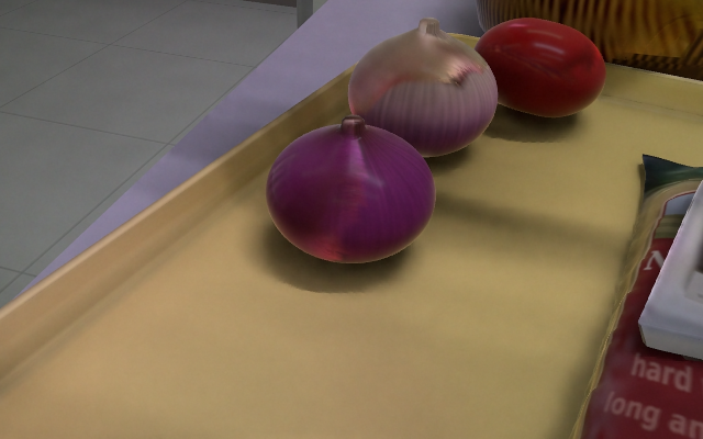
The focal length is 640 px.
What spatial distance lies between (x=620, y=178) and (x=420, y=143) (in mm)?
107

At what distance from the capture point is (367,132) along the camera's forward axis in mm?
246

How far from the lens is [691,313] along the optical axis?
0.193 meters

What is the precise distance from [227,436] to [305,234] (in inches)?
3.05

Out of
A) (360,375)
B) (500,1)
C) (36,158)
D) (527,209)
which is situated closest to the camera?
(360,375)

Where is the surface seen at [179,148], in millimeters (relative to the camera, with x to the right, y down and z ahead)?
(-93, -38, 344)

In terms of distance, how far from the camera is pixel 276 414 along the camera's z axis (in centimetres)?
20.4

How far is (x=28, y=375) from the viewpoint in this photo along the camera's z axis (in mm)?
213

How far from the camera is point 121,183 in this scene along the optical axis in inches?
65.24

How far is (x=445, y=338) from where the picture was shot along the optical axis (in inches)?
9.16

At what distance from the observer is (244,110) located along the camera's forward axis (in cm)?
38.4

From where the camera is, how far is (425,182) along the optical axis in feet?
0.818

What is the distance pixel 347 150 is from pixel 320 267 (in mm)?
52

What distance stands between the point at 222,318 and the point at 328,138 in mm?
79

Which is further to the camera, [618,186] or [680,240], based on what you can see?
[618,186]

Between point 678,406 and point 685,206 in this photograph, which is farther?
point 685,206

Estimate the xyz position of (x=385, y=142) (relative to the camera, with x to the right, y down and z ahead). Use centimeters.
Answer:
(1.3, -3.0, 24.9)
